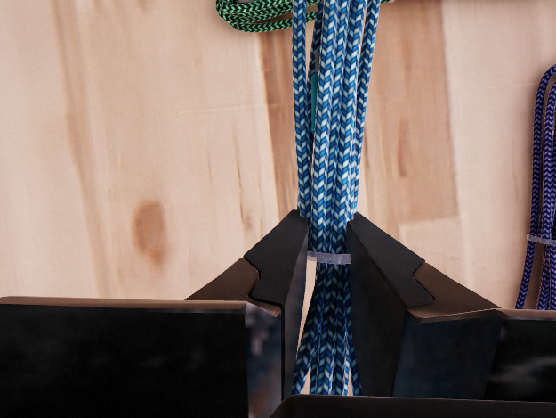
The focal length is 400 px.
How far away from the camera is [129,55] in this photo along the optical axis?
19.4cm

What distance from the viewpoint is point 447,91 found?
0.185 metres

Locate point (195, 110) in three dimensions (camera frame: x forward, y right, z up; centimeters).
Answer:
(19.5, -4.0, 4.8)

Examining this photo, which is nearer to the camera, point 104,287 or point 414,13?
point 414,13

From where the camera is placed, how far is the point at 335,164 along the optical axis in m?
0.099

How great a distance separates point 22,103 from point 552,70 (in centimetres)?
25.3

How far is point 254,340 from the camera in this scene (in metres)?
0.041

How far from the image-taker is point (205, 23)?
19.0 centimetres

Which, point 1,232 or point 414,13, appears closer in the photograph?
point 414,13

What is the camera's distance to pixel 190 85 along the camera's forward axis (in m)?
0.194

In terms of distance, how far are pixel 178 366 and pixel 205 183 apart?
0.538ft

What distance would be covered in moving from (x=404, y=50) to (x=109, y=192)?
0.159 m

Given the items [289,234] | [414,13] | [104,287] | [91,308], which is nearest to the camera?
[91,308]

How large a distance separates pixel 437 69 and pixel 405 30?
24 mm

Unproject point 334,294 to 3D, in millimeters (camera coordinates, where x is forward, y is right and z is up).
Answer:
(91, 13, -20)

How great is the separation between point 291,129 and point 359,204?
50mm

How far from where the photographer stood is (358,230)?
0.091 metres

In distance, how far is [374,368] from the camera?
0.077 metres

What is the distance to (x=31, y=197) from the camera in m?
0.205

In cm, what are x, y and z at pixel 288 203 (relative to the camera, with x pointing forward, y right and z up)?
(19.6, 0.5, 0.3)

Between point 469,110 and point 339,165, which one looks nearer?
point 339,165

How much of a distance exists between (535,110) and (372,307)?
0.158 metres

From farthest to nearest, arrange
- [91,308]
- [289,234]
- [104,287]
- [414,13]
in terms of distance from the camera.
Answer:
[104,287] > [414,13] > [289,234] > [91,308]
